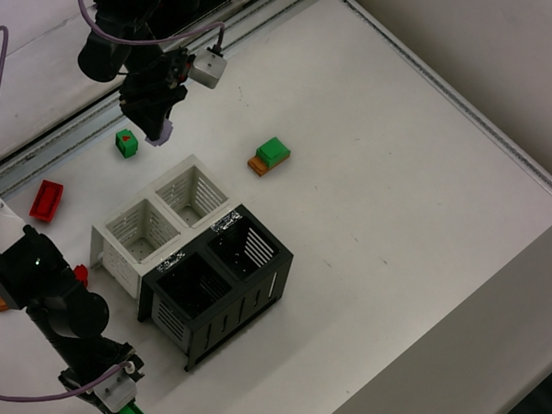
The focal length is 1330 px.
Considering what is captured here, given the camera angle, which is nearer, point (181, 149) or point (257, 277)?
point (257, 277)

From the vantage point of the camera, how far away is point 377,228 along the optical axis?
2.054 meters

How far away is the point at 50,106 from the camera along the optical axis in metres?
2.086

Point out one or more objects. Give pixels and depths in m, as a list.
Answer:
- red rectangular toy brick (41, 210): 1.967 m
- small green toy brick (129, 147): 2.037 m

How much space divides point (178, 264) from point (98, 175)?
0.932ft

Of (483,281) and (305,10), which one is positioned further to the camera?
(305,10)

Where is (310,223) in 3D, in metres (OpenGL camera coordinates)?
(0.054, -0.025, -2.043)

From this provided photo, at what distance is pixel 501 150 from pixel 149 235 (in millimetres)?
609

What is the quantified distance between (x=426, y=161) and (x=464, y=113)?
5.39 inches

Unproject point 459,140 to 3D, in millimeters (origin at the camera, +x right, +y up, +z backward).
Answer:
(298, 108, -2162)

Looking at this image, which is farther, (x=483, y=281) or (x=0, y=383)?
(x=483, y=281)

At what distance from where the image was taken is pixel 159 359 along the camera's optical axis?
1892mm

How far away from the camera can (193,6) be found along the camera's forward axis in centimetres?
216.4

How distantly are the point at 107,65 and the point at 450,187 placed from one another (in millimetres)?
646

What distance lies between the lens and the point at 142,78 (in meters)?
1.819

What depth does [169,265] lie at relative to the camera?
1822mm

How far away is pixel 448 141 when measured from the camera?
84.94 inches

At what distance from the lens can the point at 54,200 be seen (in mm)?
1997
